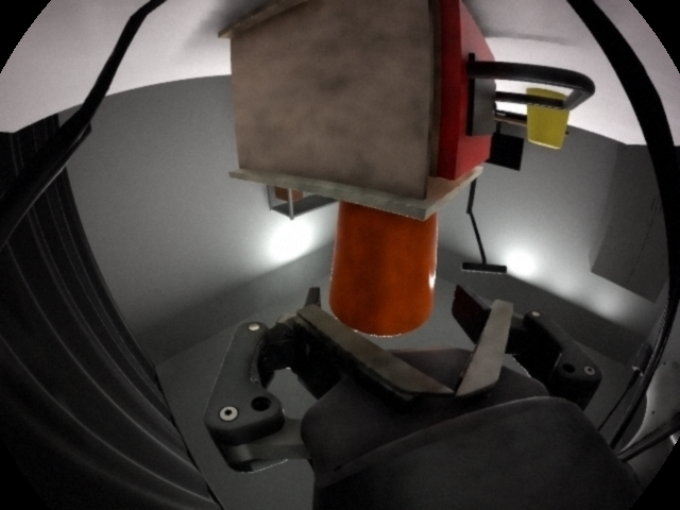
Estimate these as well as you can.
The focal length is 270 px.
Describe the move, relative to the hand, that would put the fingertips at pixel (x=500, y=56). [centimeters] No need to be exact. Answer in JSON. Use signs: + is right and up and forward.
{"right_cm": 12, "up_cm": 20, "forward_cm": 6}
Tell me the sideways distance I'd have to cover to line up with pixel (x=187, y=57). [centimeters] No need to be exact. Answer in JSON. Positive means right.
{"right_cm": -17}
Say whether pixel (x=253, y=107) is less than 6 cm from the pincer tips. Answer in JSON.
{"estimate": false}
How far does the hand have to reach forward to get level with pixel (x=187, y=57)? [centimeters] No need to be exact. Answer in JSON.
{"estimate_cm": 6}
